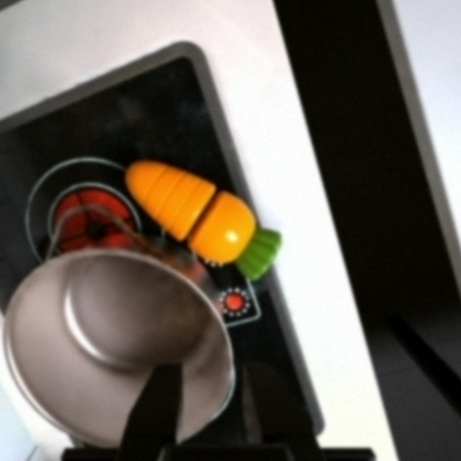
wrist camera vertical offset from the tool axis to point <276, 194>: up by 8 cm
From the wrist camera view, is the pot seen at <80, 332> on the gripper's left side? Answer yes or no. yes
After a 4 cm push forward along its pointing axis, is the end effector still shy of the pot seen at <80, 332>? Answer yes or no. yes
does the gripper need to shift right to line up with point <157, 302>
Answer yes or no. no
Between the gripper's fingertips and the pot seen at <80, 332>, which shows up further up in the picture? the pot seen at <80, 332>
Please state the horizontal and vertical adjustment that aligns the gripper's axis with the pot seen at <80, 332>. left by 9 cm and down by 2 cm
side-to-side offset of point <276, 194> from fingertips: right by 4 cm
